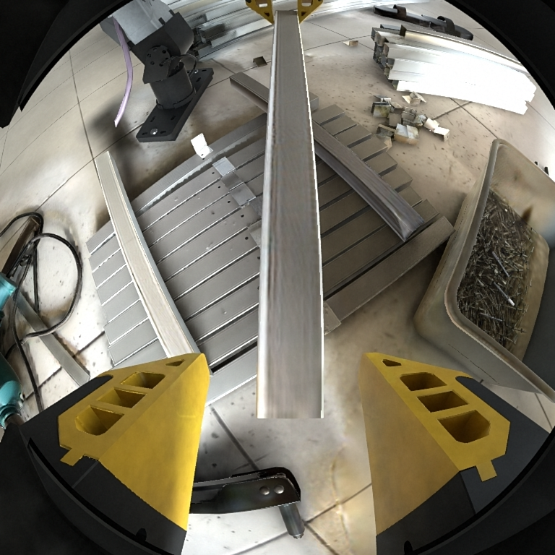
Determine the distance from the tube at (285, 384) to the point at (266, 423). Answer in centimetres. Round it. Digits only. 18
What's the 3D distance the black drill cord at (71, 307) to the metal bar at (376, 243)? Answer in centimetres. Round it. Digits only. 37
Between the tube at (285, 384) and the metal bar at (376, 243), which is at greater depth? metal bar
